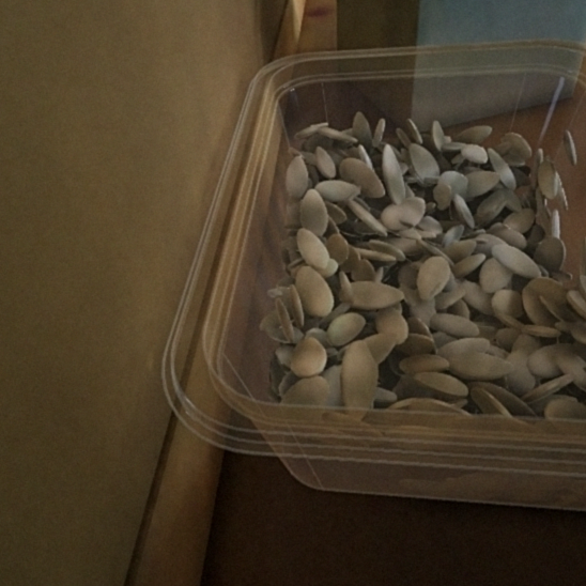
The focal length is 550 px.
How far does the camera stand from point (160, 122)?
0.14m

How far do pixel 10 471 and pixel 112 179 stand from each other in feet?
0.19

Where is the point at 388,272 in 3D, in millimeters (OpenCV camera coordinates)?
(34, -8, 201)

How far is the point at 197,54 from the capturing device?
0.561ft

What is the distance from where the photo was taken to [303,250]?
17.9 centimetres

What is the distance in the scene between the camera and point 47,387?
8.4cm

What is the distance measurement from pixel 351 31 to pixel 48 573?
35.6cm

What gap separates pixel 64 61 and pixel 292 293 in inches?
3.49

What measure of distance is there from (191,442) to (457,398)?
7.0 cm

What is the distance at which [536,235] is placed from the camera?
0.22 m

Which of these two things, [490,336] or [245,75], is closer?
[490,336]

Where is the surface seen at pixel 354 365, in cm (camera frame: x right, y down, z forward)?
(1.7, 2.0, 15.4)

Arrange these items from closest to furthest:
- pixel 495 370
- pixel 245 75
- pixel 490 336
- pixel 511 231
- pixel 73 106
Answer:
pixel 73 106 → pixel 495 370 → pixel 490 336 → pixel 511 231 → pixel 245 75

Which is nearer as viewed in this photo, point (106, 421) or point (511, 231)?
point (106, 421)

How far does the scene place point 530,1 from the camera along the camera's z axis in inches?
11.43

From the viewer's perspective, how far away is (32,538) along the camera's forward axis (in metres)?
0.08

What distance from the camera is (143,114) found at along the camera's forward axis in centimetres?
12.6

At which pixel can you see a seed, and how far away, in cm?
(465,330), 17.6 cm
